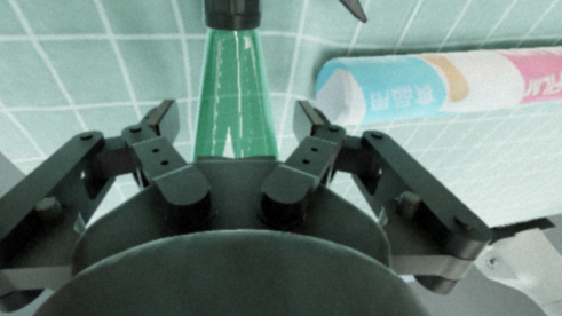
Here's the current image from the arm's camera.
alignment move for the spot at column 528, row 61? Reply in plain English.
Jog 203 mm to the right and 28 mm up.

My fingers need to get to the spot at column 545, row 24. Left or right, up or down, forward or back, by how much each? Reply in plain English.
244 mm to the right, 49 mm up and 47 mm forward to get there.

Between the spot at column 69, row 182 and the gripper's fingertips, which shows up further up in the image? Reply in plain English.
The gripper's fingertips are further up in the image.

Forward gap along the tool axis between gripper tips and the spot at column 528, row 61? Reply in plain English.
Looks like 14 mm.

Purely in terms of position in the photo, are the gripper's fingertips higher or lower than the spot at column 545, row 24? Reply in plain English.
The gripper's fingertips are lower in the photo.

